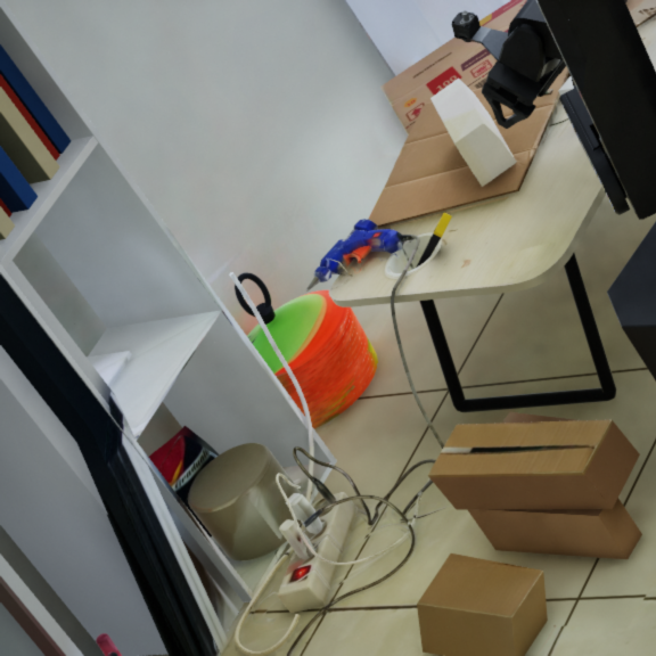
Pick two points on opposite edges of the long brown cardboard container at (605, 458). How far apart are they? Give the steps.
Actual size: about 10.3 cm
Opposite edges: (533, 422), (534, 508)
Size in pixels = sqrt((534 - 533)^2 + (508 - 422)^2) = 86 px
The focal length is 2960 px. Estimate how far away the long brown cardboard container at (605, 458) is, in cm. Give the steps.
Distance from the camera = focal length * actual size / size in pixels = 2960 * 10.3 / 86 = 354.5 cm
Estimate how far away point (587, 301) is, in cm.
370.8
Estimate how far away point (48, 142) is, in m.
3.685
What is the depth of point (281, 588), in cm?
374.5
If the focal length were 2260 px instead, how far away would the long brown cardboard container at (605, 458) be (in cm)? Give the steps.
Distance from the camera = focal length * actual size / size in pixels = 2260 * 10.3 / 86 = 270.7 cm
